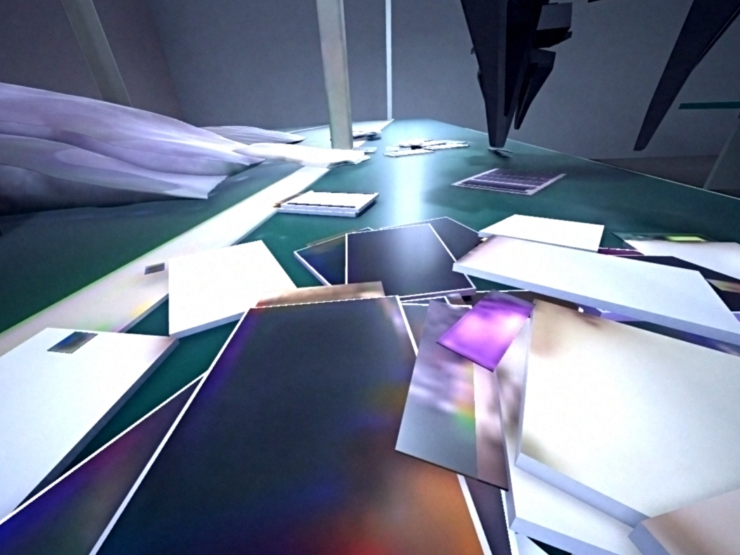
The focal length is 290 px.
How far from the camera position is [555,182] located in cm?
25.9

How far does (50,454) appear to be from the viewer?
6.0cm

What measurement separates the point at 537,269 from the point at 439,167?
296 mm

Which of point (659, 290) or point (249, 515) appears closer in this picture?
point (249, 515)

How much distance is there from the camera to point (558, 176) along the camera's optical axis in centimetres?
27.5

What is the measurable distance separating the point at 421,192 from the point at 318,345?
0.211 m

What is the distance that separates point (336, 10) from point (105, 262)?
0.526m

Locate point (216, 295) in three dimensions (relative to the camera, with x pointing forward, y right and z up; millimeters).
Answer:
(109, -58, -7)

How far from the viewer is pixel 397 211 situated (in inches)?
8.10

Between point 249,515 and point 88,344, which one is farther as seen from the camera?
point 88,344

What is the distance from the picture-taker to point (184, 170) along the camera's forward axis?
295 millimetres

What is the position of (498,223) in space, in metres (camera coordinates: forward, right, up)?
(0.151, 0.067, 0.028)

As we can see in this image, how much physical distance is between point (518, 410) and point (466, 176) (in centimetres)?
29.9

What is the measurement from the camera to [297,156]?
35.9cm

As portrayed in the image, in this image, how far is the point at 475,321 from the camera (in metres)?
0.057

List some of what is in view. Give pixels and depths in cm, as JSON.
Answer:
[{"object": "white panel", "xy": [667, 304], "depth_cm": 7.2}]

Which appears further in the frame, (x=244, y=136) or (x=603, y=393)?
(x=244, y=136)

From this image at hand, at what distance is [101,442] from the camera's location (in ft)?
0.215
